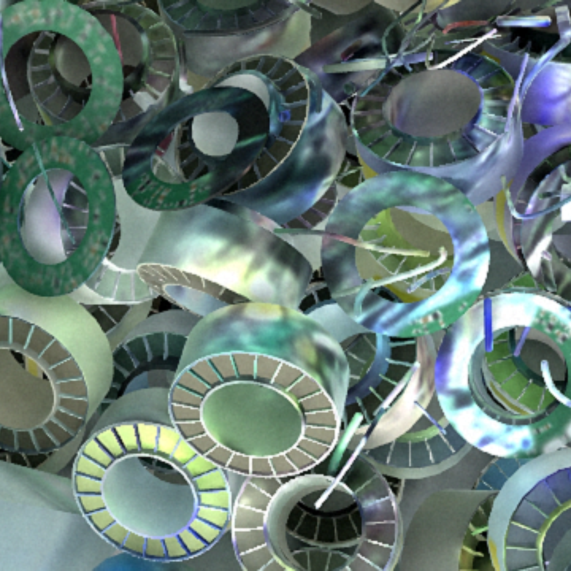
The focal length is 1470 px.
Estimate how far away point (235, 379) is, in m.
0.536
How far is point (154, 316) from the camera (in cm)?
63.9
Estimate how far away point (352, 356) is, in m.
0.635
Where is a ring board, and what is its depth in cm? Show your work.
Pixel: (248, 103)
Opposite edges: (127, 190), (266, 106)
Span in the image = sqrt((266 - 127)^2 + (190 - 106)^2) = 162 px
Physical span ≈ 6.5 cm
Distance = focal length * physical span / span in the image = 1470 * 6.5 / 162 = 59.0 cm
